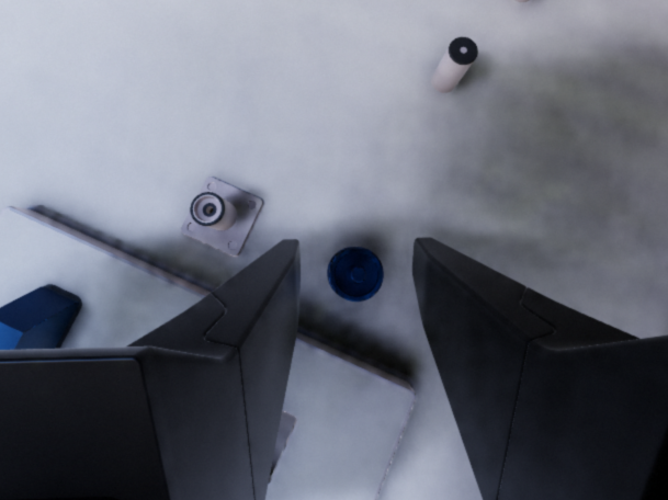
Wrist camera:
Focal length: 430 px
> What does the blue stepped cylinder near (361, 284) measure across? I need it in inches.
0.5 in.
